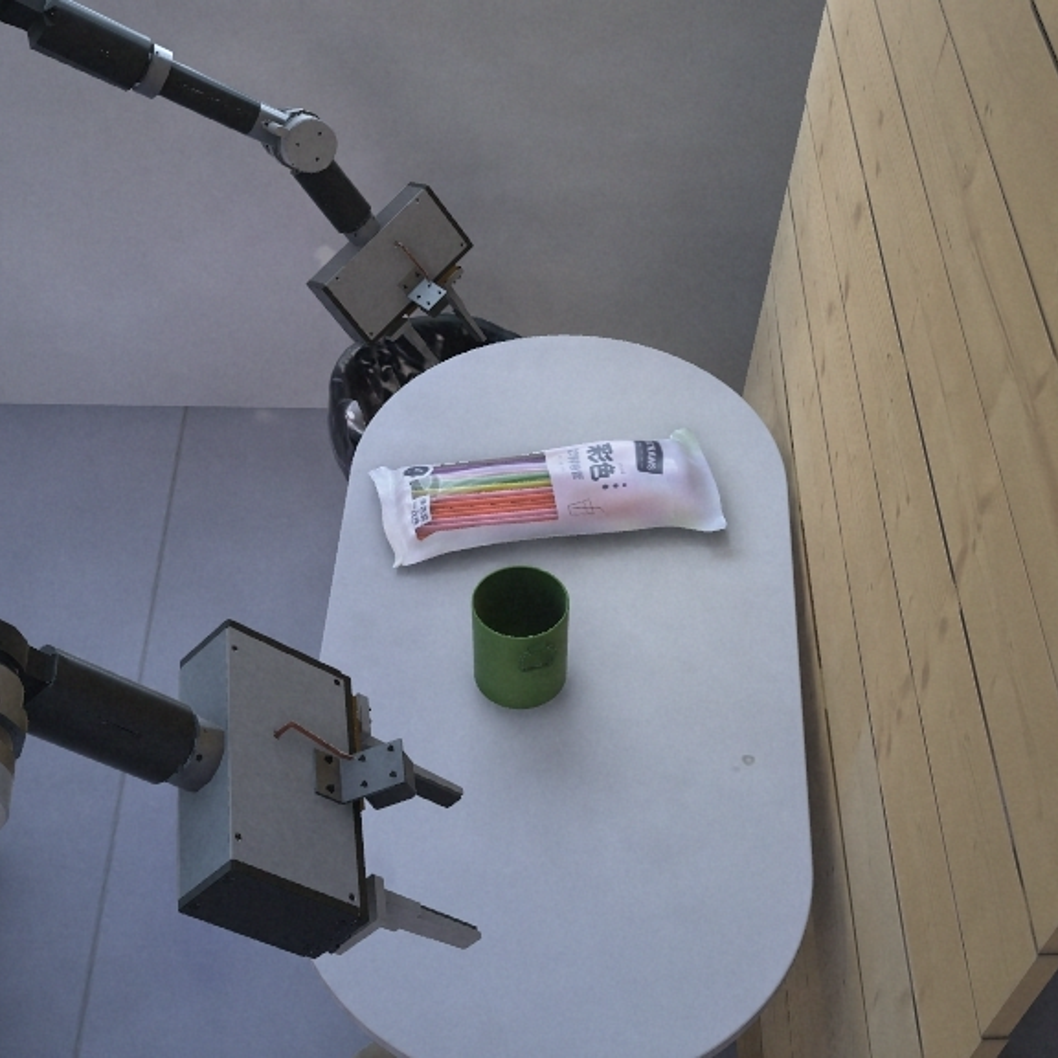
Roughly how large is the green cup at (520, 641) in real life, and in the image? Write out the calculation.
True size ≈ 11.5 cm
Edge pixels: (520, 565), (520, 708)
Apparent size = 708 - 565 = 143 px
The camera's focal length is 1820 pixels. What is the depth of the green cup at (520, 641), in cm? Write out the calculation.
Distance = focal length · true size / apparent size = 1820 · 11.5 / 143 = 146.4 cm
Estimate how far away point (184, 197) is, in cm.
210.5
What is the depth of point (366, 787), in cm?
91.2
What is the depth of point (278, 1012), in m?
1.752
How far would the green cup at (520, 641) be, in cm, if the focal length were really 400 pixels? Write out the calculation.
Distance = focal length · true size / apparent size = 400 · 11.5 / 143 = 32.2 cm
